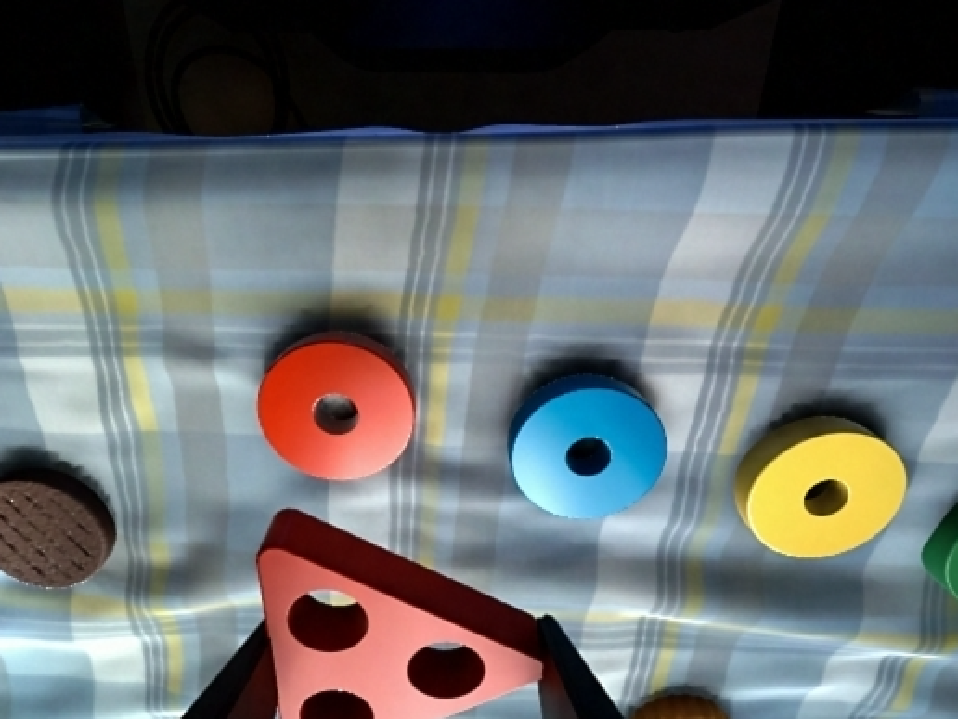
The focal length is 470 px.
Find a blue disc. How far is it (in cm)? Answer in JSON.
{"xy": [585, 396], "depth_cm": 12.9}
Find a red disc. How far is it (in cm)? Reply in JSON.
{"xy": [310, 444], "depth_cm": 13.6}
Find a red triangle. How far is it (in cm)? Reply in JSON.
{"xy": [329, 654], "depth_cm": 7.7}
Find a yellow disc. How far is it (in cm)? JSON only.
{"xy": [860, 493], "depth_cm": 13.7}
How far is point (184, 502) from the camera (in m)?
0.153
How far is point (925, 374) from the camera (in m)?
0.134
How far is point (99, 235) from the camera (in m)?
0.121
